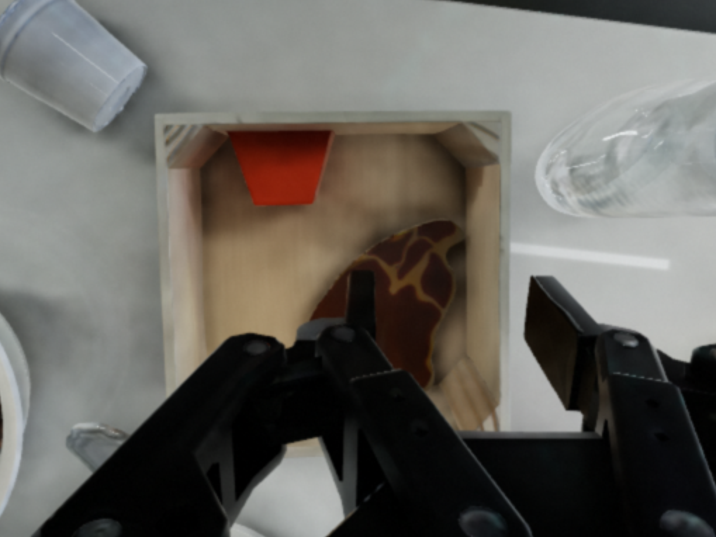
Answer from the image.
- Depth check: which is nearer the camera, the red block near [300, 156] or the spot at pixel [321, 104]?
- The red block near [300, 156].
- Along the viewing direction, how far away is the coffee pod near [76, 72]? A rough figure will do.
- 21 cm.
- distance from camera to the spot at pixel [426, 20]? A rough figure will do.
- 25 cm.
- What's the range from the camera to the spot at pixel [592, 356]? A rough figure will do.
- 13 cm.
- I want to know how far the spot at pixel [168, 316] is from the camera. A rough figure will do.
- 21 cm.
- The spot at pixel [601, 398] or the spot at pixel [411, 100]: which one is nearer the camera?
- The spot at pixel [601, 398].
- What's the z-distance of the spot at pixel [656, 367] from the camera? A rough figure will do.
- 11 cm.
